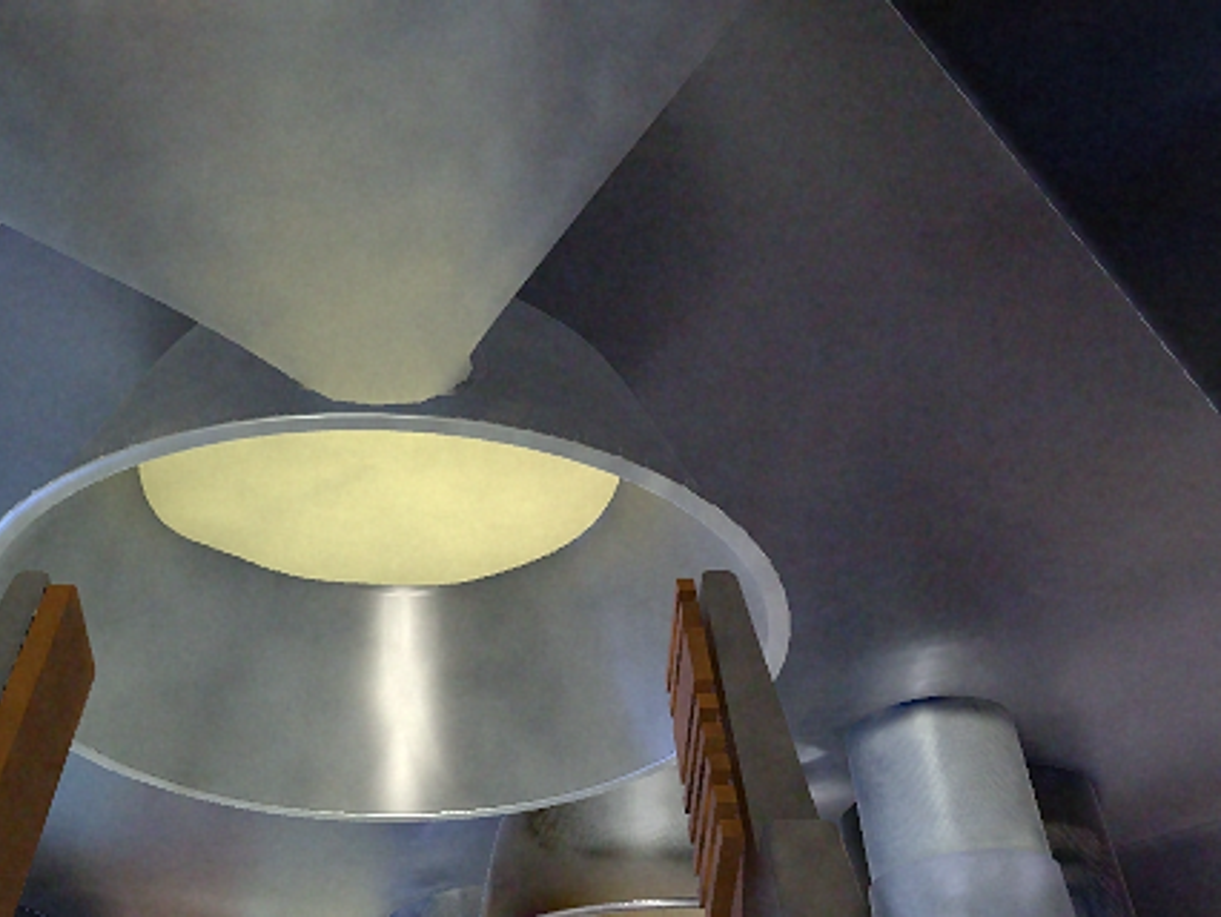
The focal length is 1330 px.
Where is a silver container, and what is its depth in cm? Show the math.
Pixel: (973, 752)
Opposite edges: (857, 801), (1026, 769)
Size in pixels = sqrt((1026 - 857)^2 + (801 - 769)^2) = 172 px
Actual size: about 5.8 cm
Depth = focal length * actual size / size in pixels = 1330 * 5.8 / 172 = 44.8 cm
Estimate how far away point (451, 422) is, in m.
0.23
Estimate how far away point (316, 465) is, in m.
0.33
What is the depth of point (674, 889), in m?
0.46
